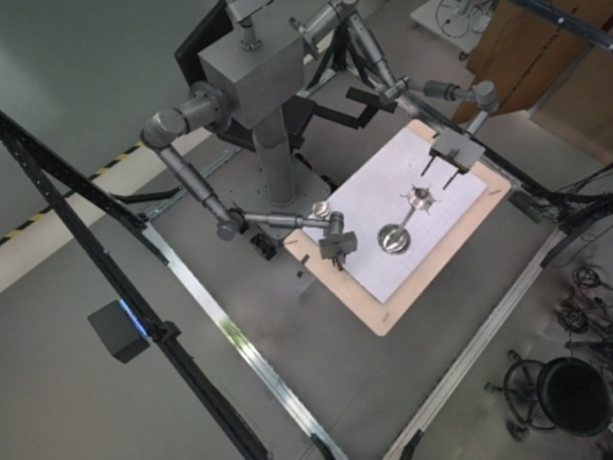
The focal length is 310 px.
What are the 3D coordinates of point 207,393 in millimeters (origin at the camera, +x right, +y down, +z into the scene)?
(-274, 455, 877)

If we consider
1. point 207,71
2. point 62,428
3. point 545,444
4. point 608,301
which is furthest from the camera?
point 608,301

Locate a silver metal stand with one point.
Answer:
(392, 239)

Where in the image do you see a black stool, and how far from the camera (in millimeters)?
[580, 405], 1314 millimeters

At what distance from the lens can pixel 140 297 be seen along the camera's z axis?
1.010 meters

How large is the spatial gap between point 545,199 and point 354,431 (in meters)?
1.964

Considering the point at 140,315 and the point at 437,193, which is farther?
the point at 437,193

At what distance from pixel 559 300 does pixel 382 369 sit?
119.6cm

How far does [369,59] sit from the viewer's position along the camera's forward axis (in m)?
1.201

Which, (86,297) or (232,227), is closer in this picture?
(232,227)

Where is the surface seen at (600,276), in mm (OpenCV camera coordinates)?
(1879, 297, 1963)

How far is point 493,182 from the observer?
152.8cm

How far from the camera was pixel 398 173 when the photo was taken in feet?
5.053

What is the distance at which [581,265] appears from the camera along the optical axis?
1995 millimetres

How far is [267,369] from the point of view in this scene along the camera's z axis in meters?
1.806

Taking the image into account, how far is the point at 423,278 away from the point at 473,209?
1.422 ft

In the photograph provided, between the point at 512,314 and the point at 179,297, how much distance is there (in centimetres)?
207.5

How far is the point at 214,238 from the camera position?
216.2 centimetres

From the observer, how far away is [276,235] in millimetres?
1837
